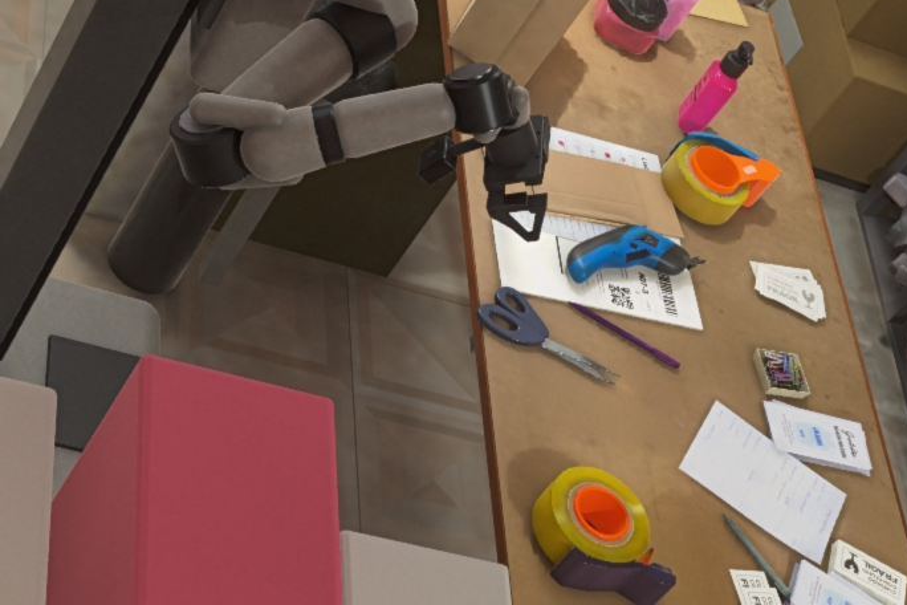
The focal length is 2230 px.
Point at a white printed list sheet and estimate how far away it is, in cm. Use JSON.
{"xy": [617, 155], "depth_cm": 303.2}
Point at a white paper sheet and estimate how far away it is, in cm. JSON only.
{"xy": [727, 454], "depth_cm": 275.9}
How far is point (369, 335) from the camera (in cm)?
392.6
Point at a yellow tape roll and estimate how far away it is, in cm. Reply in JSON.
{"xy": [578, 547], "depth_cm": 247.7}
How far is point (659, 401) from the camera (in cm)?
276.6
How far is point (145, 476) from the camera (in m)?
1.021
